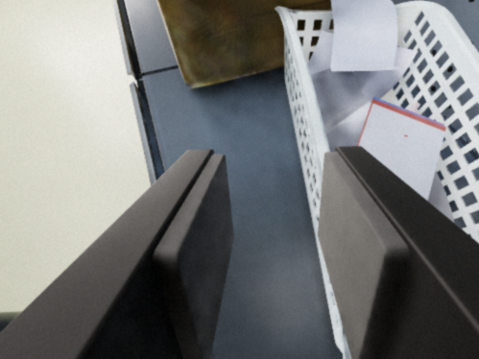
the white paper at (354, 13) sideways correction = 7 cm right.
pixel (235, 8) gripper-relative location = 3 cm left, then 7 cm up, then 18 cm forward.
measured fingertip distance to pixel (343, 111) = 17 cm.
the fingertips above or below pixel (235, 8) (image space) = Below.
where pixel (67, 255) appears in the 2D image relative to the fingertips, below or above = Below.
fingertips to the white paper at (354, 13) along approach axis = 19 cm.
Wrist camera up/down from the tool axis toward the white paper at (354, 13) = Up.
